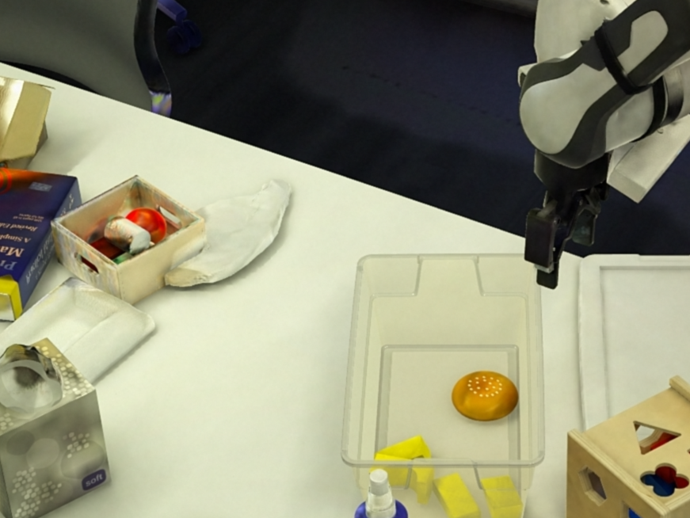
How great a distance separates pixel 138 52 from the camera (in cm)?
285.0

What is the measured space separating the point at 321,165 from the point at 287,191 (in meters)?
1.355

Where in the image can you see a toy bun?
[491, 405]

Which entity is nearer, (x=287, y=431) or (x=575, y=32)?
(x=575, y=32)

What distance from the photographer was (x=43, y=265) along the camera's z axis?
2423 mm

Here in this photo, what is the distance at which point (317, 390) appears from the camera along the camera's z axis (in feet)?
7.338

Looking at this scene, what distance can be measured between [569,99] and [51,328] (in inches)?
31.23

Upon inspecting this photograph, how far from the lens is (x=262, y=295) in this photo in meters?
2.373

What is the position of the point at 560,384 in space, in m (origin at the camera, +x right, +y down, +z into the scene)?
(0.236, 0.137, 2.224)

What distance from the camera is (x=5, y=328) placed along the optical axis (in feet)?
7.712

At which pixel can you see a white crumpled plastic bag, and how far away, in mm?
(249, 232), 2432 mm

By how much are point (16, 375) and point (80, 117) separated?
663 millimetres

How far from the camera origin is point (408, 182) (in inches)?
150.07

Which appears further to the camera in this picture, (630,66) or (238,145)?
(238,145)

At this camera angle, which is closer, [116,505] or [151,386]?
[116,505]

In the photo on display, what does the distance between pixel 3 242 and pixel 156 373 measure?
10.96 inches

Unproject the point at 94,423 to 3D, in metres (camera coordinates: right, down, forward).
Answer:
(-0.258, 0.169, 2.081)

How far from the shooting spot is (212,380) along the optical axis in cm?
225.9

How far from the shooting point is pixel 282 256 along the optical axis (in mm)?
2431
